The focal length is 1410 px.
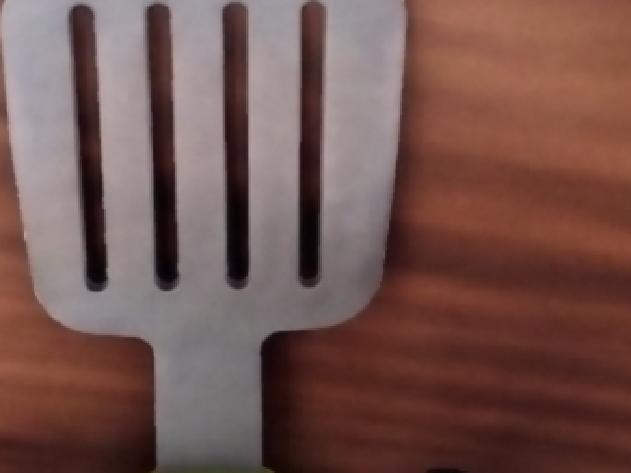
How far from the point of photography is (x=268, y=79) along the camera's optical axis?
127mm

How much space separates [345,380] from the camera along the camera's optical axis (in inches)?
5.79

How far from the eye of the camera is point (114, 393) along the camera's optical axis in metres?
0.146

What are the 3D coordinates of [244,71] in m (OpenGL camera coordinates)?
(-0.007, 0.015, -0.131)

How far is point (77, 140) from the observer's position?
0.128 m

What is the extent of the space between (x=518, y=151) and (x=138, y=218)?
0.120 feet

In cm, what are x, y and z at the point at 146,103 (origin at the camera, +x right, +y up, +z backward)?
(-1.5, 1.2, -12.7)

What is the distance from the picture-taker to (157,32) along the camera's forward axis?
0.420 ft

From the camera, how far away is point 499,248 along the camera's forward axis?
141 mm

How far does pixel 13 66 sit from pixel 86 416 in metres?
0.040

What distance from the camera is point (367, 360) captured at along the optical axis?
0.146m

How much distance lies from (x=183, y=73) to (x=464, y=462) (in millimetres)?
55

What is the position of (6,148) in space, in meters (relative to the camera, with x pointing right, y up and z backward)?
(-0.029, 0.008, -0.132)

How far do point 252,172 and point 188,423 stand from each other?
0.027 m

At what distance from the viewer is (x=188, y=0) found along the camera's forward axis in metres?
0.124

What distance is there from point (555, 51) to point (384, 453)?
47 mm

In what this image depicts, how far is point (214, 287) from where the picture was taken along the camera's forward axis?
13.5 cm
